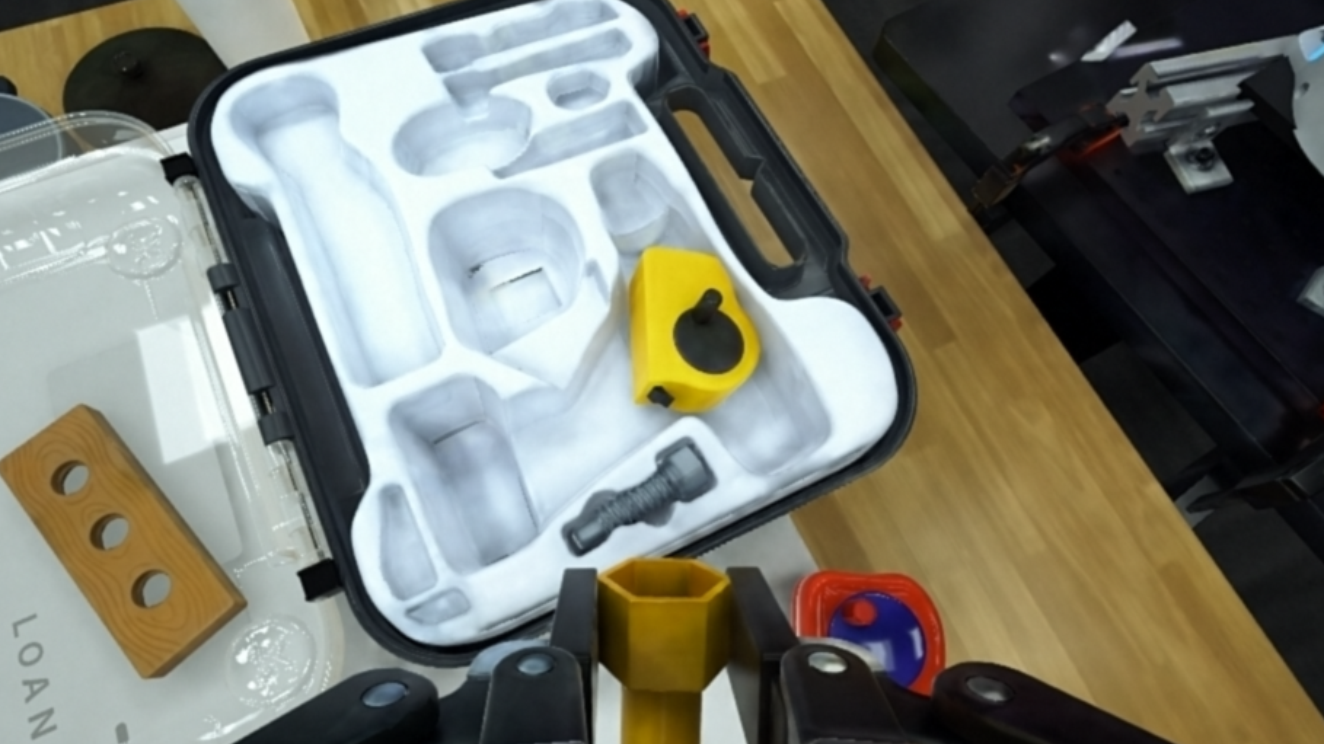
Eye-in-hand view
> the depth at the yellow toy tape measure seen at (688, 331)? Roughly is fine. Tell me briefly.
Depth: 0.24 meters.
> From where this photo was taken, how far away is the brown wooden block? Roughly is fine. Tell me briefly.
0.23 meters.
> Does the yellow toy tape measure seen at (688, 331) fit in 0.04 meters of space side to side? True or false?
false
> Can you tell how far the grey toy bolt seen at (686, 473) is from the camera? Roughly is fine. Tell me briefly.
0.21 meters or so.
